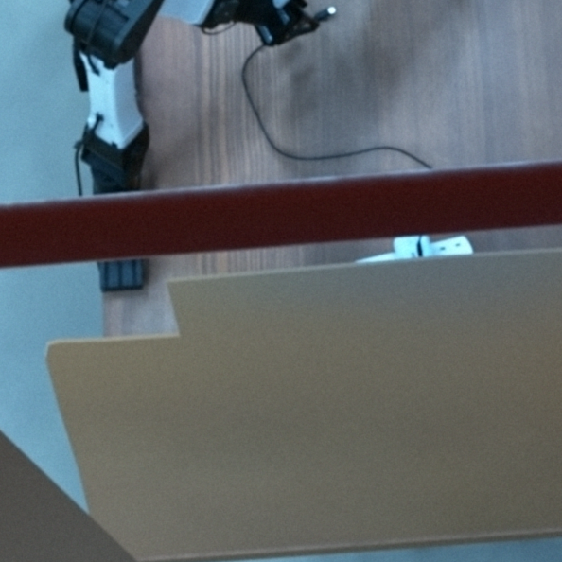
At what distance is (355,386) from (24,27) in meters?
1.911

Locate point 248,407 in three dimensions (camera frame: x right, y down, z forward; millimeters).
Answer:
(-40, 154, 3590)

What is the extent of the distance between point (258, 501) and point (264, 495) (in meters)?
0.022

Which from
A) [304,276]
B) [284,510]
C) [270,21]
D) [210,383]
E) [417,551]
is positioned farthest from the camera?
[417,551]

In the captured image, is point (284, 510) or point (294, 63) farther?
point (294, 63)

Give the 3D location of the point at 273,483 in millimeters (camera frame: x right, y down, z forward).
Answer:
(-9, 263, 3801)

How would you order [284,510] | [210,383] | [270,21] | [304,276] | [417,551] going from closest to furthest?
[304,276], [210,383], [284,510], [270,21], [417,551]

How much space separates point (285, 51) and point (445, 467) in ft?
2.758

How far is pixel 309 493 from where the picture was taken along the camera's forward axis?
3834 millimetres

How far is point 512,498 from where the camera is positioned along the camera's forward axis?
3.882 metres

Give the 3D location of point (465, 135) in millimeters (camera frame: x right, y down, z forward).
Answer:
(267, -211, 4267)

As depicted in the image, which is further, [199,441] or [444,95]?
[444,95]

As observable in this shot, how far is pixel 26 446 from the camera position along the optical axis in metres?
4.905

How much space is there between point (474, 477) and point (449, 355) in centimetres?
36.9

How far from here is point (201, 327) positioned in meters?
3.392

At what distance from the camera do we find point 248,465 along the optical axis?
3.746 meters

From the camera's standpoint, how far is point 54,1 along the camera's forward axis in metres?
5.308

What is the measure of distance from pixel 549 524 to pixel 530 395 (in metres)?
0.417

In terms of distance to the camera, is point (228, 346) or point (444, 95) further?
point (444, 95)

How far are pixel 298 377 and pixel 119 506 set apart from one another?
1.419 feet

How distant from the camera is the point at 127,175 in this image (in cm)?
413.5

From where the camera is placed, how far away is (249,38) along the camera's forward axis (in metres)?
4.370

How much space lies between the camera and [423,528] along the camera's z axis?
12.987ft
